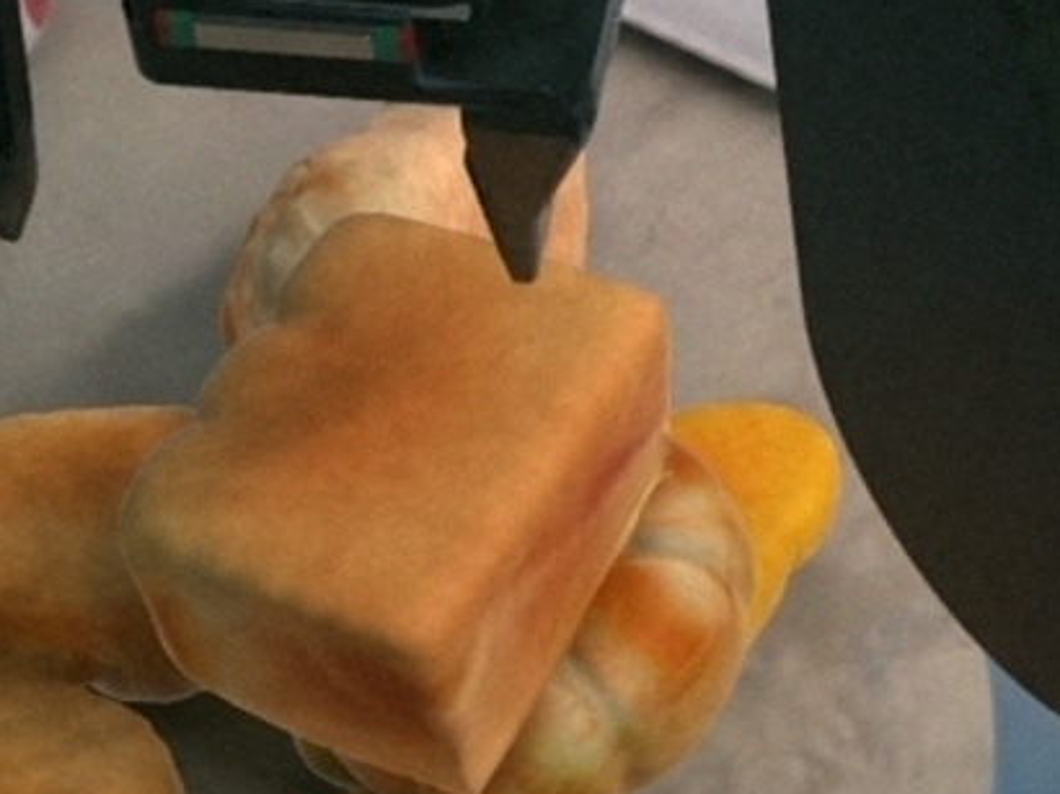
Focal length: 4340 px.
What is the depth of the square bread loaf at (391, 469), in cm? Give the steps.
Real size ≈ 8.1 cm
Endpoints: (214, 367), (596, 588)
Apparent size = √((596 - 214)² + (588 - 367)²) = 441 px
Depth = focal length × real size / apparent size = 4340 × 8.1 / 441 = 79.7 cm
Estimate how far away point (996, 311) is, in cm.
40.4
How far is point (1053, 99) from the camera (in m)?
0.38
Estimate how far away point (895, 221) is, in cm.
41.2
